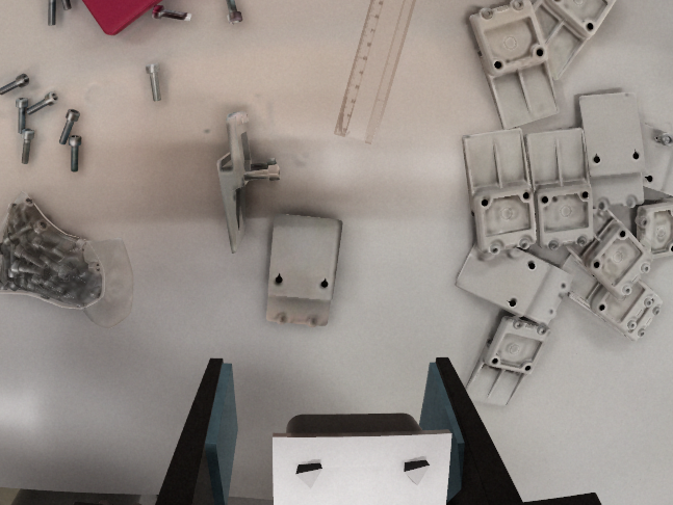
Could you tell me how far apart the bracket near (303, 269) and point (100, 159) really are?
0.166 m.
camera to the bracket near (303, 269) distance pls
0.360 m.
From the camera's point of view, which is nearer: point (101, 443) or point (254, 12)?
Point (254, 12).
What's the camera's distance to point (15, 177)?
0.336 m.
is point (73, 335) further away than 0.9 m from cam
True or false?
False.
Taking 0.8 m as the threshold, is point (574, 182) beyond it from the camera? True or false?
False.
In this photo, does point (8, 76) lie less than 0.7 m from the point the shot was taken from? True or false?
True.
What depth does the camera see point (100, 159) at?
0.339 m.
